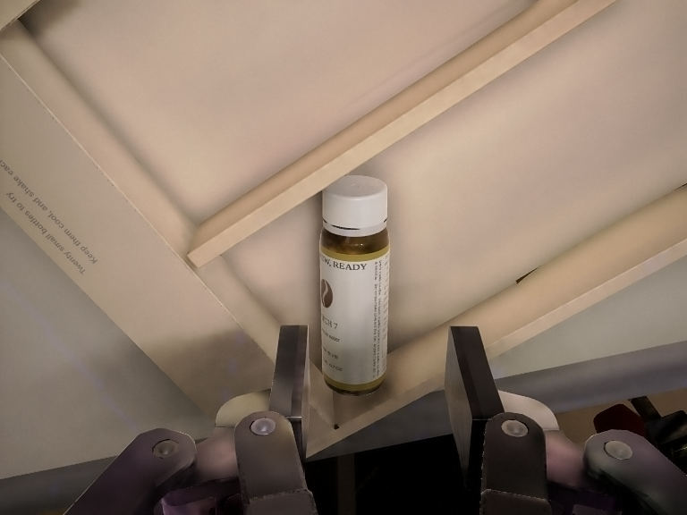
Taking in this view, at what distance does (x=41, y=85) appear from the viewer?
210 millimetres

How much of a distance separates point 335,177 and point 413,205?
43 millimetres

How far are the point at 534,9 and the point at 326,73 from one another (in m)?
0.07

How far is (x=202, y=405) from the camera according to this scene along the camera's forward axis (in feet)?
0.84

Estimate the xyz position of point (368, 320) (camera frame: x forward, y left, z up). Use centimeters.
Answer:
(24.1, -0.9, -2.2)

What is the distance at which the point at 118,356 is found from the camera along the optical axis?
0.28 metres

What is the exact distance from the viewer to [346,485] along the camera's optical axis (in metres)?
0.48

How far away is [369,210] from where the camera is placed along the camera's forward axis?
0.22 m

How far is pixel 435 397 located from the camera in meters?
0.29

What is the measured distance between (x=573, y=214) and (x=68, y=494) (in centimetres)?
25.0

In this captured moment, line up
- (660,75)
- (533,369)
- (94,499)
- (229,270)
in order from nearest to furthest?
(94,499)
(660,75)
(229,270)
(533,369)

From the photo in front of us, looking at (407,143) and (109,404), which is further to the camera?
(109,404)

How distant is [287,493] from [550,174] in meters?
0.16

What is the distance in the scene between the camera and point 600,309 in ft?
0.89

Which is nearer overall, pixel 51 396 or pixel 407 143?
pixel 407 143

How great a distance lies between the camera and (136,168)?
236 millimetres

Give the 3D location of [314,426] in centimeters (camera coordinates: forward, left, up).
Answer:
(26.1, 1.1, -6.3)
